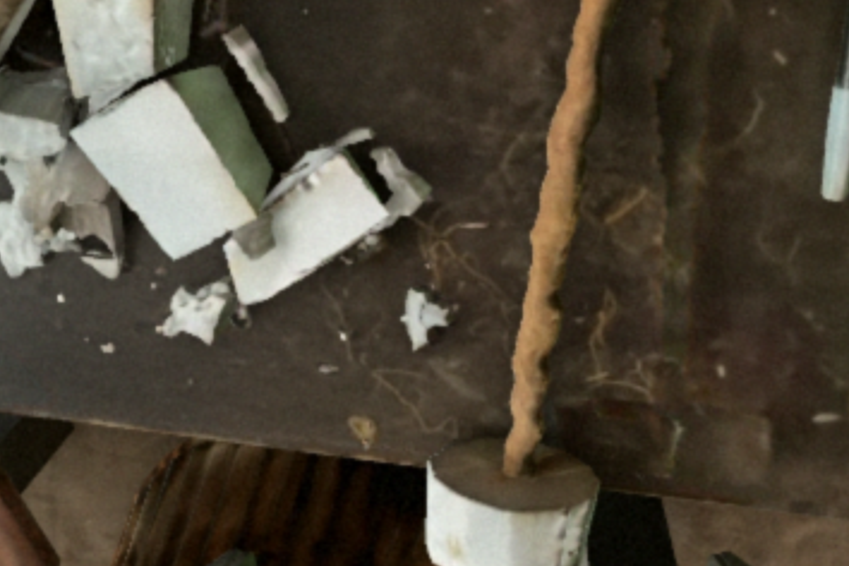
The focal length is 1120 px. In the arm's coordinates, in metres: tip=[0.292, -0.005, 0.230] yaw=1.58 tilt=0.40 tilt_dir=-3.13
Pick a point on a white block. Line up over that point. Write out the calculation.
White block: pixel (176, 121)
Spot straight below the gripper: (501, 129)
Error right in the image ≈ -0.102 m
Error up in the image ≈ 0.008 m
Image right, in the arm's axes = (cos(yaw), sin(yaw)) = (cos(1.58), sin(1.58)) = (-0.009, 1.000)
Image up, in the arm's axes = (-sin(yaw), cos(yaw)) = (-1.000, -0.009)
Move = error right · image right + error up · image up = -0.102 · (-0.009, 1.000) + 0.008 · (-1.000, -0.009) = (-0.007, -0.102) m
Target = tip + move = (0.292, -0.005) + (-0.007, -0.102) = (0.285, -0.107) m
Distance to move = √((-0.007)² + (-0.102)²) = 0.102 m
Lined up already (within 0.02 m)? 0.102 ≥ 0.02, so no
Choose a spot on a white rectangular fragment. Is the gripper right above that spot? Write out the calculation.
White rectangular fragment: pixel (308, 214)
Spot straight below the gripper: (501, 129)
Error right in the image ≈ -0.064 m
Error up in the image ≈ -0.025 m
Image right, in the arm's axes = (cos(yaw), sin(yaw)) = (cos(1.58), sin(1.58)) = (-0.009, 1.000)
Image up, in the arm's axes = (-sin(yaw), cos(yaw)) = (-1.000, -0.009)
Move = error right · image right + error up · image up = -0.064 · (-0.009, 1.000) + (-0.025) · (-1.000, -0.009) = (0.026, -0.064) m
Target = tip + move = (0.292, -0.005) + (0.026, -0.064) = (0.318, -0.069) m
Distance to move = √(0.026² + (-0.064)²) = 0.069 m
Lined up (within 0.02 m)? 0.069 ≥ 0.02, so no
